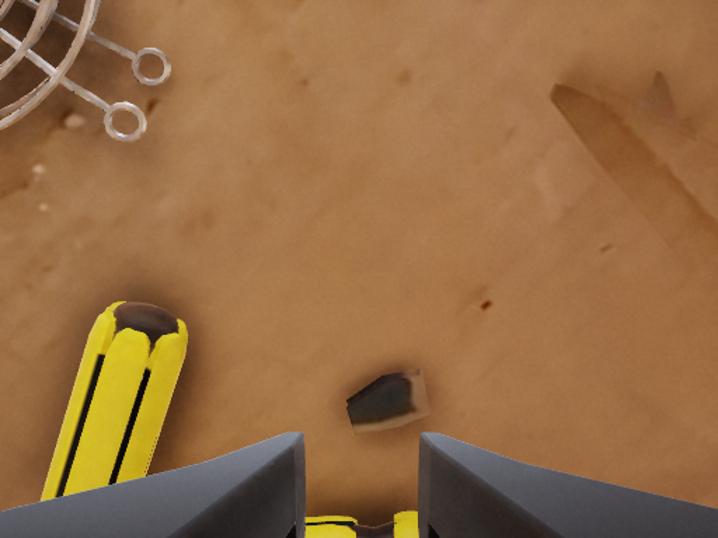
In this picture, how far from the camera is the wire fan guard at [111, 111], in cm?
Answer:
roughly 15.3 centimeters
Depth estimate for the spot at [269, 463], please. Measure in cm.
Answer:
roughly 7.3 centimeters
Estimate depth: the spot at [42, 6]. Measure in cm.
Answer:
roughly 14.4 centimeters
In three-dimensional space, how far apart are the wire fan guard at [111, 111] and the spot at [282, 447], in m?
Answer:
roughly 0.095 meters
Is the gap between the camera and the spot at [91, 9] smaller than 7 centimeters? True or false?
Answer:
false
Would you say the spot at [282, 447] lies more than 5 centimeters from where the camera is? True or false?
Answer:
true
